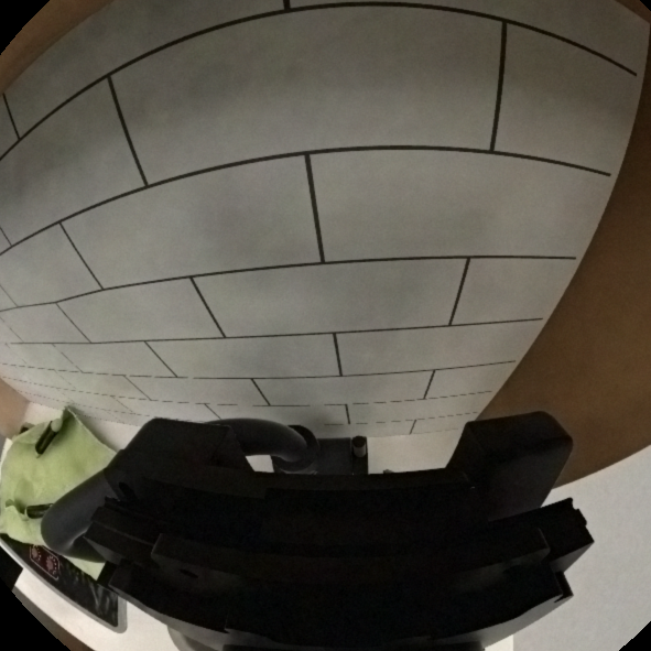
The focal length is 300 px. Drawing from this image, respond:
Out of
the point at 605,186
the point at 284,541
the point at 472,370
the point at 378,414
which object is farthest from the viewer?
the point at 378,414

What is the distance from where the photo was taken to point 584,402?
0.284 feet

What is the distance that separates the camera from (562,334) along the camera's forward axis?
104mm

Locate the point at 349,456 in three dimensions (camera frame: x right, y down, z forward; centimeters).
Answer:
(1.5, 8.6, 18.3)

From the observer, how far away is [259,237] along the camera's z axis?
0.088m

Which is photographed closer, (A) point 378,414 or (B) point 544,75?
(B) point 544,75

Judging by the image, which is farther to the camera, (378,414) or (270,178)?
(378,414)

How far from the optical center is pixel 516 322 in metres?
0.117

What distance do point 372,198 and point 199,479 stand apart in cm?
7.7

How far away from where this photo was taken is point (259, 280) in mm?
103

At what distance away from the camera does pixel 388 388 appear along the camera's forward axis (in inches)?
6.52

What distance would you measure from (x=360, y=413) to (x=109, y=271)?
16.9 centimetres

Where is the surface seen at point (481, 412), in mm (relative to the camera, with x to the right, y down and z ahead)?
(120, 68, 202)

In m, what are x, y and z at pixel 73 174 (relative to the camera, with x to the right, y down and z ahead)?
(-0.085, -0.048, 0.065)

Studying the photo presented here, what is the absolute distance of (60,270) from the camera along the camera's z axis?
0.319ft

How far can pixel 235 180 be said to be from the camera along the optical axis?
0.239 ft

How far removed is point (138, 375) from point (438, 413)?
21.0 cm

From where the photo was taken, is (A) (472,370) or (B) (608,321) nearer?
(B) (608,321)

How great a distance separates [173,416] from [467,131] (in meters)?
0.268

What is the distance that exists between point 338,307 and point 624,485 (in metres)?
1.071

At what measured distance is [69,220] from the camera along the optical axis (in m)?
0.078

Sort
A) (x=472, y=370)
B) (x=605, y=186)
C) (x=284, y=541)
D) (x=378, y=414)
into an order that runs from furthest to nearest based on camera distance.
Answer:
1. (x=378, y=414)
2. (x=472, y=370)
3. (x=605, y=186)
4. (x=284, y=541)

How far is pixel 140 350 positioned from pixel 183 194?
4.17 inches
